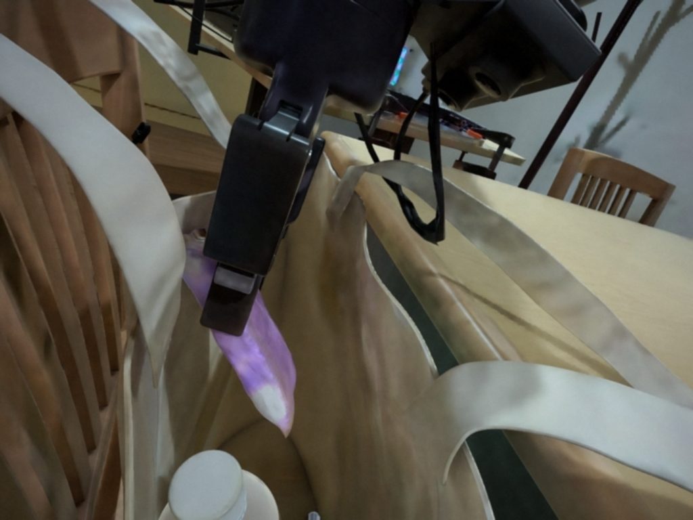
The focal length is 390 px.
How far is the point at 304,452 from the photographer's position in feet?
1.58

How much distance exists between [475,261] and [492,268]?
17 millimetres

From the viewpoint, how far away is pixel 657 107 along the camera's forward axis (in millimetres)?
1420

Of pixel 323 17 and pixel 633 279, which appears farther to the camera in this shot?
pixel 633 279

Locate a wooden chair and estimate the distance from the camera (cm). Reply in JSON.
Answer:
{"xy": [581, 158], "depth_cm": 104.6}

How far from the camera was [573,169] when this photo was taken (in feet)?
3.45

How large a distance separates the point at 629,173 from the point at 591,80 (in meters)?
0.47

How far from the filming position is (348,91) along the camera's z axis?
0.545 feet

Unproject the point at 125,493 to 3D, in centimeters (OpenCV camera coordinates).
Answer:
(-5.6, 5.9, 10.0)

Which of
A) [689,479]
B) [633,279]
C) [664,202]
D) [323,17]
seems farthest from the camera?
[664,202]

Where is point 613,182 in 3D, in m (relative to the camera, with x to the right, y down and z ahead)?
(0.800, -0.232, 1.179)

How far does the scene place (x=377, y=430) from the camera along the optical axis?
273mm

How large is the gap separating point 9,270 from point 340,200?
0.613 ft

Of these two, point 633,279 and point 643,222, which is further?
point 643,222

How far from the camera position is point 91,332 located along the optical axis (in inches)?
13.03

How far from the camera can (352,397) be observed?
316 mm

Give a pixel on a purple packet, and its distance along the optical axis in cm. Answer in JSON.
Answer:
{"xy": [264, 363], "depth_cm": 20.3}

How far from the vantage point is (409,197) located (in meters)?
0.48

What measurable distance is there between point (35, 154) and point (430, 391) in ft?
0.88
